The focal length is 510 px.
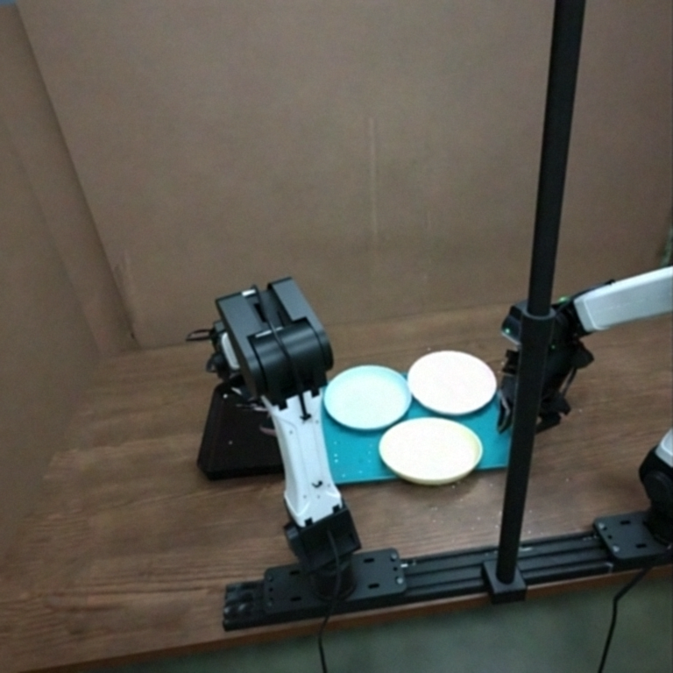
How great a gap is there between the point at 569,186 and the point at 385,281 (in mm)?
504

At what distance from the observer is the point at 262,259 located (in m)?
1.269

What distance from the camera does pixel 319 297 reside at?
1342mm

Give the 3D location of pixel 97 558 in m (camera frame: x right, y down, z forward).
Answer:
(-0.393, 0.366, 0.835)

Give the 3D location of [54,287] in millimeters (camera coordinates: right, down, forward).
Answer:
(-644, -111, 1160)

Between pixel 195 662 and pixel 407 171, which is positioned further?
pixel 195 662

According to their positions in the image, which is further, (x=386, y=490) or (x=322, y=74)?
(x=322, y=74)

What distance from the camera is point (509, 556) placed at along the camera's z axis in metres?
0.655

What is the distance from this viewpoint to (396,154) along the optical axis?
1169 mm

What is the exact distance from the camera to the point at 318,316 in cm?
137.3

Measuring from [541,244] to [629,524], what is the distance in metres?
0.544

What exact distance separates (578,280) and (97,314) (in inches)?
50.48

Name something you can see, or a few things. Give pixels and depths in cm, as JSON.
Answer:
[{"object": "pale yellow plate", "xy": [407, 451], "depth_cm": 95.1}, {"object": "pale pink plate", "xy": [466, 374], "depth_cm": 112.3}, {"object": "light blue plate", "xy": [380, 393], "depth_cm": 109.9}]

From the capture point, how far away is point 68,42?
3.246ft

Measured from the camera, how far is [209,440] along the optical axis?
1.022 metres

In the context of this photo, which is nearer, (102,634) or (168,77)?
(102,634)

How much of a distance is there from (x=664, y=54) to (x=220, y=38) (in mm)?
950

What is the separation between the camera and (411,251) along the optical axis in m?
1.301
